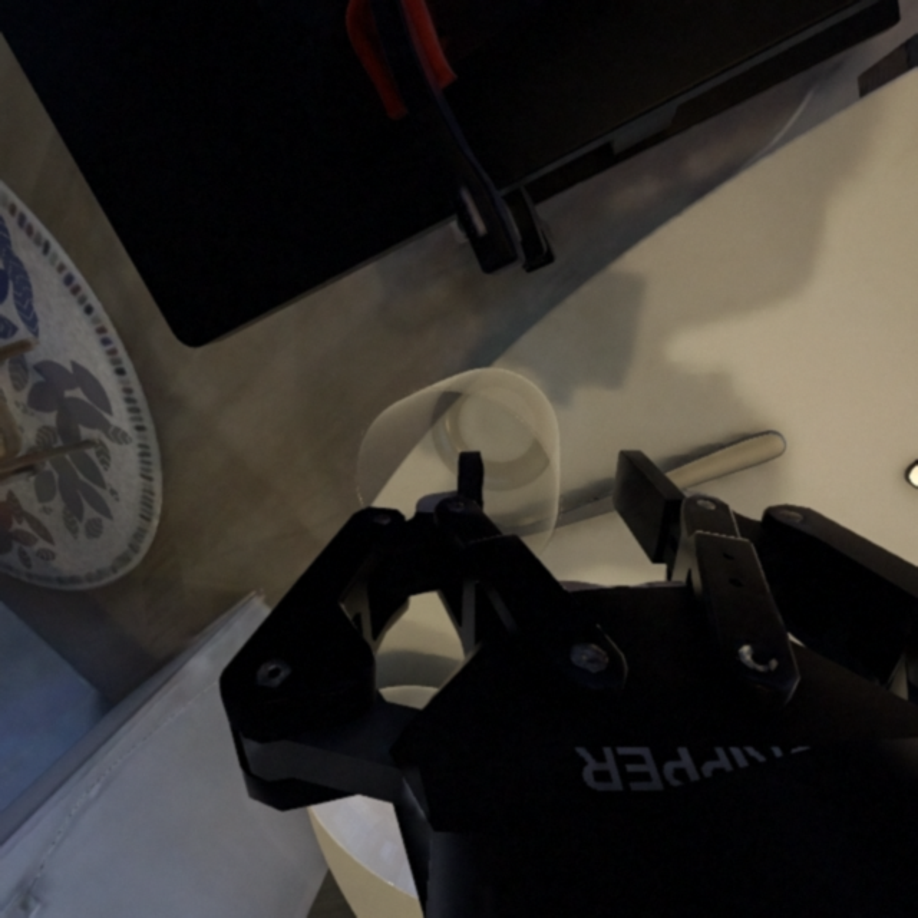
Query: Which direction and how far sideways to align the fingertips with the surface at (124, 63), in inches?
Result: left 7.4 in
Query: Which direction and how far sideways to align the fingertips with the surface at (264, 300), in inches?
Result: left 5.2 in
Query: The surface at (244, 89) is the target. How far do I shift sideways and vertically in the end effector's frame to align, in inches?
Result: left 5.0 in, up 5.5 in
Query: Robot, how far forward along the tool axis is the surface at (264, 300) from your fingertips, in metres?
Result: roughly 0.113 m
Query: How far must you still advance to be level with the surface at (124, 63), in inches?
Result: roughly 5.1 in
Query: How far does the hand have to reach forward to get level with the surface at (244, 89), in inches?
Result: roughly 4.3 in
